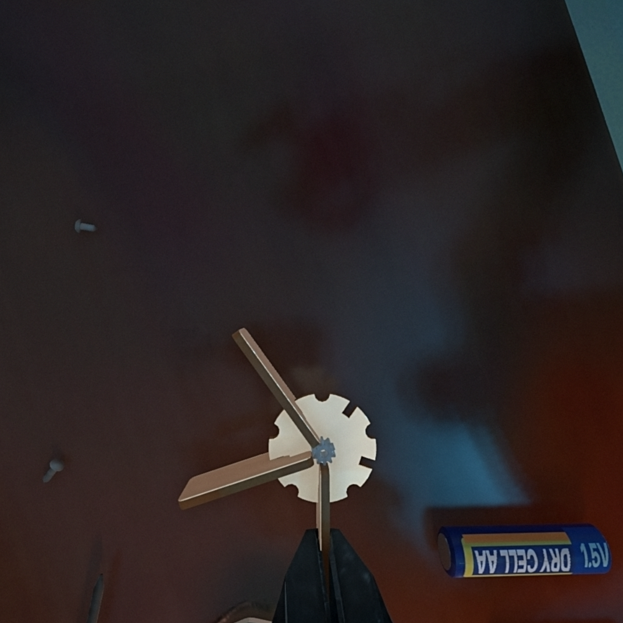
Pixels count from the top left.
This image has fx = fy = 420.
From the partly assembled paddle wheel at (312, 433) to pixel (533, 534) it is 0.085 metres.
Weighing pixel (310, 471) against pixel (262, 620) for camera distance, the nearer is pixel (310, 471).
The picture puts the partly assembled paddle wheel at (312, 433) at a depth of 0.106 metres.
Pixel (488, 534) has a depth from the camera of 0.138 metres.
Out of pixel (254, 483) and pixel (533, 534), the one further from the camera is pixel (533, 534).
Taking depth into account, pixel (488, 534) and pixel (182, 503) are 0.096 metres apart.
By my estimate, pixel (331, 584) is 0.100 metres from the camera.
